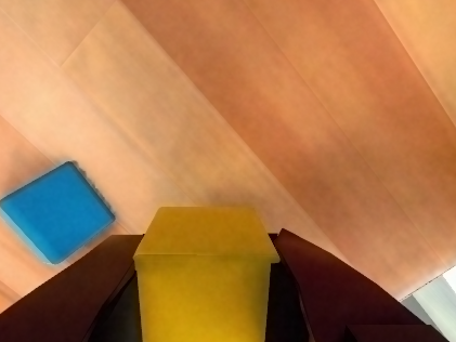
How much approach distance remains between the fingertips and the blue block at x=47, y=204? I need it in m.

Around 0.024m.

Do we move right or left to line up with the blue block at x=47, y=204?

Left.

